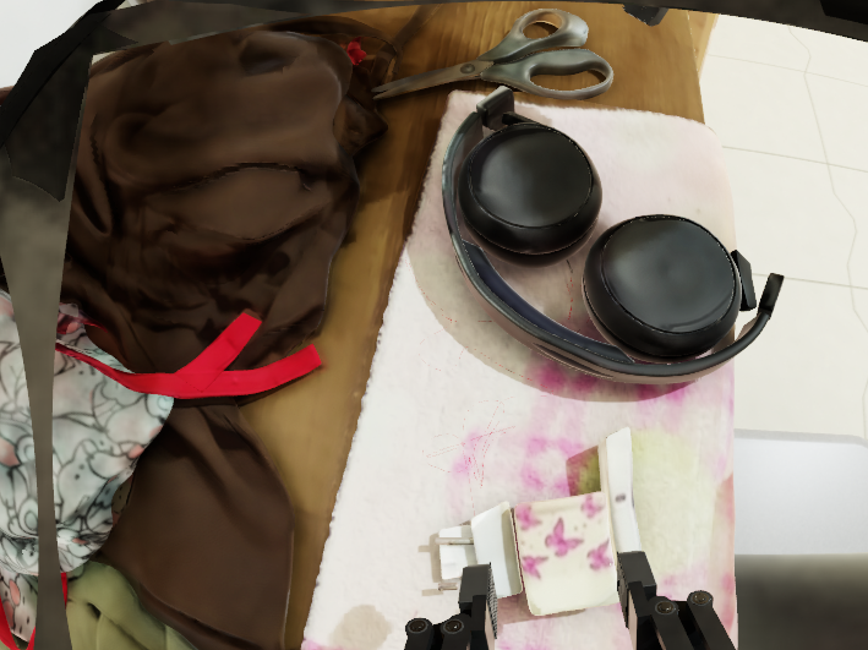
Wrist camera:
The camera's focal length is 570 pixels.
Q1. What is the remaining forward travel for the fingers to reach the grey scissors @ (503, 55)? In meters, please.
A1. 0.225 meters.

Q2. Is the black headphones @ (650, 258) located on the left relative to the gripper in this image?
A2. No.

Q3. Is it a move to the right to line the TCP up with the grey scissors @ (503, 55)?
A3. No.

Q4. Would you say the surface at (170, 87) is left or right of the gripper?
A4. Left.

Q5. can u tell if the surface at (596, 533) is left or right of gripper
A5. Right.

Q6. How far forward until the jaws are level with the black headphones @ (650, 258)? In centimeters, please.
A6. 10.6 centimeters.

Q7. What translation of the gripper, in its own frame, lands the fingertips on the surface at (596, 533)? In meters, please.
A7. Right: 0.020 meters; down: 0.014 meters; forward: 0.041 meters.

